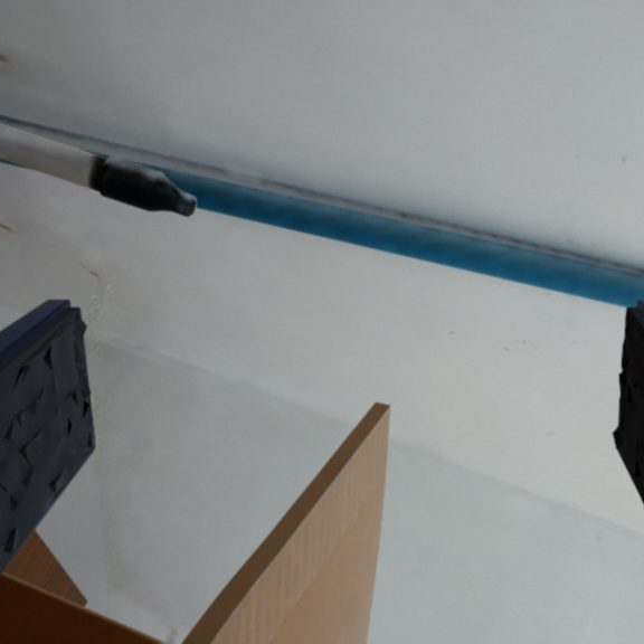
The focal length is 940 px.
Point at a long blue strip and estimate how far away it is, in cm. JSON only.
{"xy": [628, 293], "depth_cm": 59.4}
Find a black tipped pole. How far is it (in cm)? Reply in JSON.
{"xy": [70, 160], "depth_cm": 57.3}
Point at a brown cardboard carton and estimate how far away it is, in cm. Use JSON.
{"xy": [316, 542], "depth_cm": 27.4}
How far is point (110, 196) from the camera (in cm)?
57.7
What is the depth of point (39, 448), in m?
0.135
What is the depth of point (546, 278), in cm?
60.7
